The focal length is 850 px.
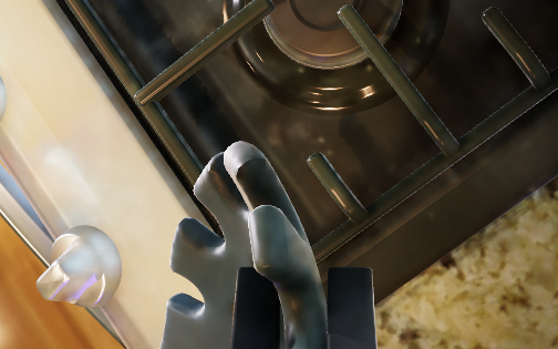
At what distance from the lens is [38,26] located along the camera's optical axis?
1.651ft

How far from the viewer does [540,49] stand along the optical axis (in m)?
0.469

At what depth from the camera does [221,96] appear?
51.4cm

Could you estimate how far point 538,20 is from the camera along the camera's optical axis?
1.540ft

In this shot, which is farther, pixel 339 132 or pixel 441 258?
pixel 339 132

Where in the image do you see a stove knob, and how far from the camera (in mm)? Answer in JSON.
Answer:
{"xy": [76, 264], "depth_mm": 474}

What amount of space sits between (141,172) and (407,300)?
0.545ft

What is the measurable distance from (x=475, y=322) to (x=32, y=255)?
1201 millimetres

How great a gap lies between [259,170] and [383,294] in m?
0.335

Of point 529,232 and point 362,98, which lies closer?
point 529,232

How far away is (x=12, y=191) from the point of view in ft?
1.918

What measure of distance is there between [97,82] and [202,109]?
2.50 inches

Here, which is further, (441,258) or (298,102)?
(298,102)

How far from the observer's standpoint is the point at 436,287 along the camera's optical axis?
0.459 metres

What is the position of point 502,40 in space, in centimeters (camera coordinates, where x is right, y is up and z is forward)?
(11.4, 6.9, 43.2)

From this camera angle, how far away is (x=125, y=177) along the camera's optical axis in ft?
1.602

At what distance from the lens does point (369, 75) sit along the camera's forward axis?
0.484 m

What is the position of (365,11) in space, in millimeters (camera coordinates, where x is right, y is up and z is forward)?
(49, 91, 473)
